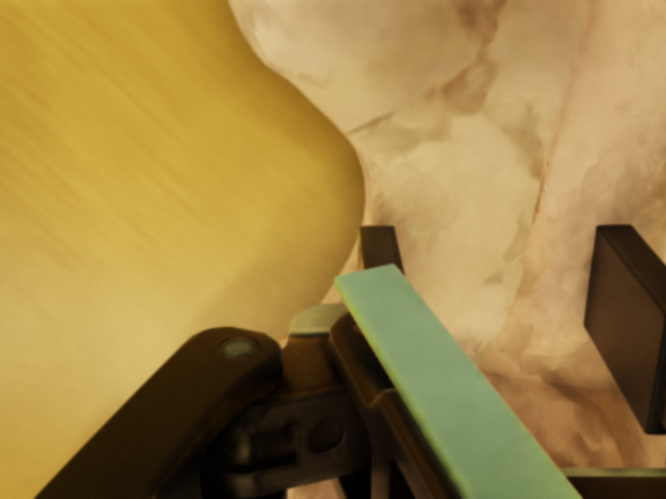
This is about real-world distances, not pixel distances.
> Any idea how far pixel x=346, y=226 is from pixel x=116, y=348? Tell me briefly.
Approximately 6 cm.
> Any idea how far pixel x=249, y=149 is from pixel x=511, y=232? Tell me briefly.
Approximately 6 cm.
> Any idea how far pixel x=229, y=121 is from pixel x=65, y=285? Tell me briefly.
Approximately 6 cm.
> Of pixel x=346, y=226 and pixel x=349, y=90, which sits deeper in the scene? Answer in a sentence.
Pixel x=346, y=226 is deeper.
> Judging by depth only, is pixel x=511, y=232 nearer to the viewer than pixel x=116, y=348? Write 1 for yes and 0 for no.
1
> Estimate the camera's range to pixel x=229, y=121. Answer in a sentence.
Pixel x=229, y=121 sits about 19 cm away.
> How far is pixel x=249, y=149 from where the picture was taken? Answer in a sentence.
It's about 19 cm away.
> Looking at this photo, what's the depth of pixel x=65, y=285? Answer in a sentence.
That's 21 cm.
